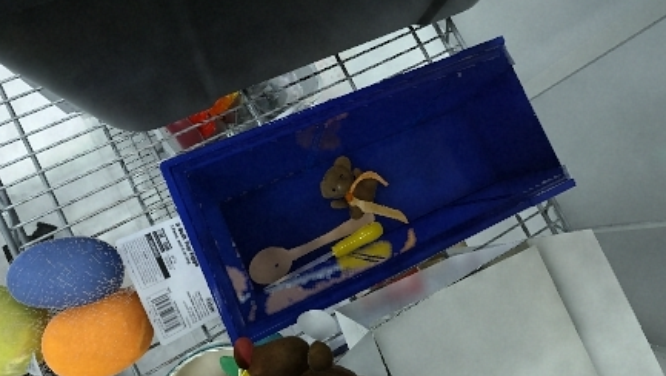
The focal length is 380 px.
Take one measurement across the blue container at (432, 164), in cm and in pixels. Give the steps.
Physical span ~ 13.4 cm
Opposite edges: (335, 97), (406, 269)
Span in the image = sqrt((406 - 335)**2 + (269 - 97)**2) = 186 px
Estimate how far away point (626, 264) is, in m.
1.121
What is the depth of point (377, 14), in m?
0.366
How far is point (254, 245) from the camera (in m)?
0.374
